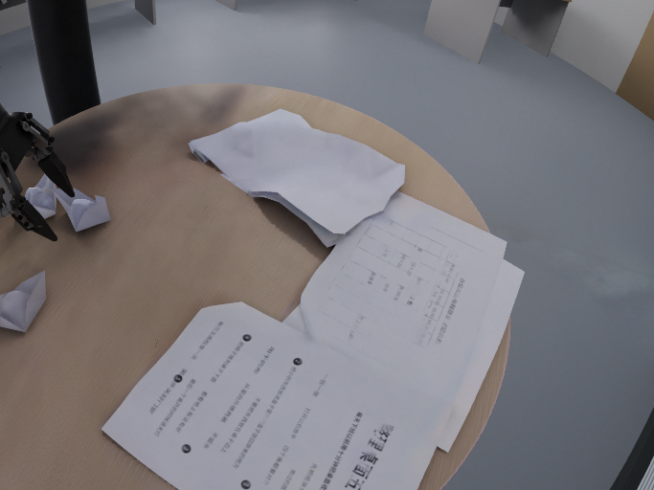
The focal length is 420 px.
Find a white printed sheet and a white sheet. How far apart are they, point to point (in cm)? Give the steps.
White printed sheet: pixel (412, 305), depth: about 48.4 cm
White sheet: pixel (498, 322), depth: about 48.5 cm
Difference in the image plane: about 11.4 cm
Depth difference = 48.5 - 48.4 = 0.1 cm
Distance = sqrt(difference in the image plane^2 + depth difference^2) = sqrt(11.4^2 + 0.1^2) = 11.4 cm
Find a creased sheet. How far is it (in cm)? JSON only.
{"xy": [337, 201], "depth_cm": 57.6}
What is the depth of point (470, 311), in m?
0.490
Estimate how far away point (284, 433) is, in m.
0.364
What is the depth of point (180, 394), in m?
0.371
